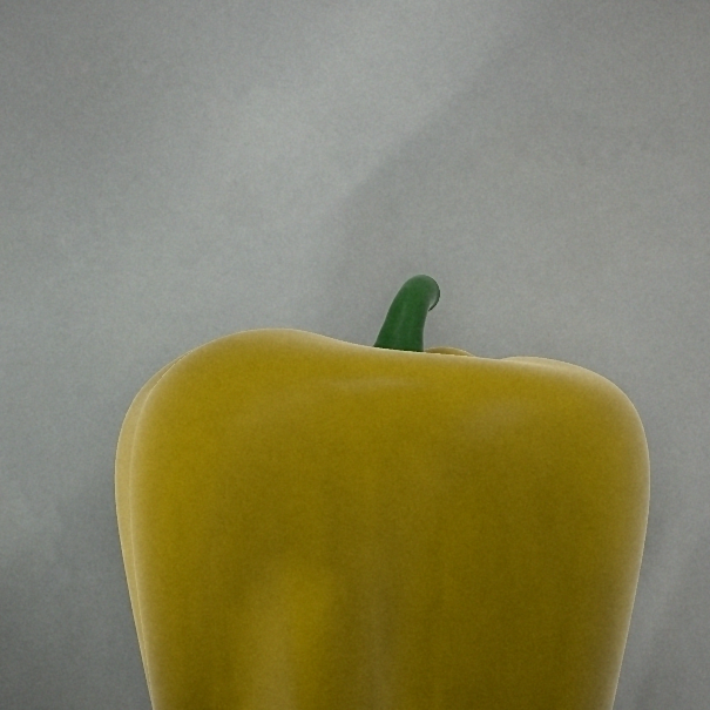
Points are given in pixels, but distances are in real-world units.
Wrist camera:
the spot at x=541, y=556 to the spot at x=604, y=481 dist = 14 mm
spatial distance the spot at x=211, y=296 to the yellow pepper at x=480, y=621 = 129 mm
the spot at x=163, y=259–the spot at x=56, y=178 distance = 41 mm
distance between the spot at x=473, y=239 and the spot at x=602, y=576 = 112 mm
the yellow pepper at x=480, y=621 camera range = 105 mm
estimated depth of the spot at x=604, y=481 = 113 mm
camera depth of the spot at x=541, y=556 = 107 mm
